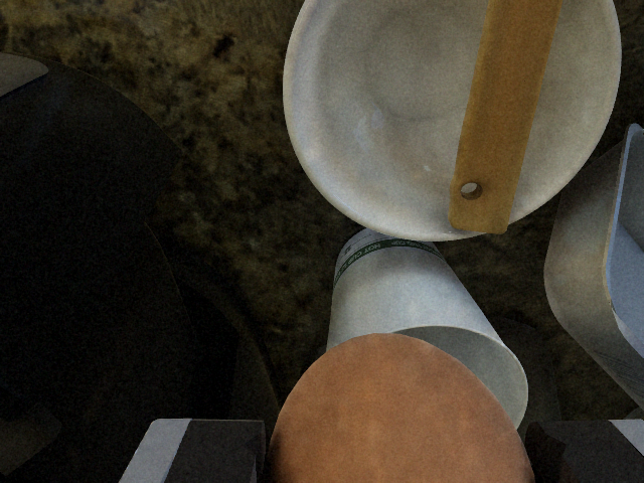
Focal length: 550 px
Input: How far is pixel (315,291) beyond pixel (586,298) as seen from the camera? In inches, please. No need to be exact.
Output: roughly 5 inches
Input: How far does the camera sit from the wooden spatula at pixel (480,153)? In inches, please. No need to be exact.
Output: roughly 8 inches
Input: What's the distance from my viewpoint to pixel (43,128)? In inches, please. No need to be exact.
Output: roughly 7 inches
